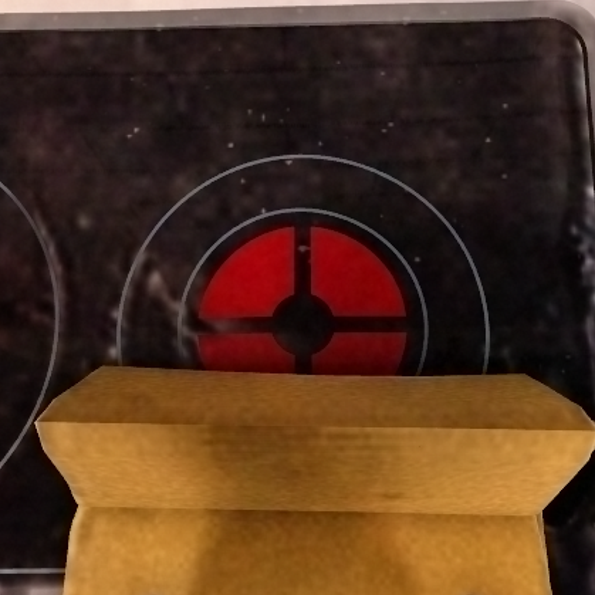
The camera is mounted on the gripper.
Estimate the real-world distance between the spot at (114, 90) and the spot at (178, 581). 5.0 inches
The spot at (209, 443) vs the spot at (58, 48): is the first one farther from the camera? Answer yes or no. no
Would you say the spot at (169, 413) sits under 2 inches away from the camera? Answer yes or no. no
